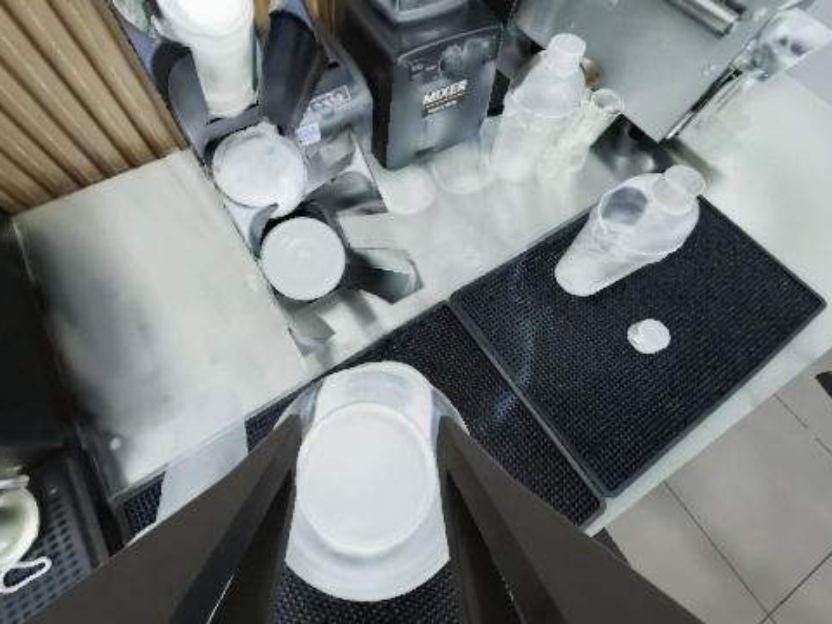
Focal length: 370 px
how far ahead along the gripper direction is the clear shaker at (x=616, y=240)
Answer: 0.292 metres
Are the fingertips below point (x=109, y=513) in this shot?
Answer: No
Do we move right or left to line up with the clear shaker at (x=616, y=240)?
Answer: Right
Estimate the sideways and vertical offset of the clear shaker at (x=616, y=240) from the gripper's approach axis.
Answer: 0.256 metres to the right, then 0.026 metres down
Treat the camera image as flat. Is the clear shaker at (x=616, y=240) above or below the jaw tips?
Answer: Above
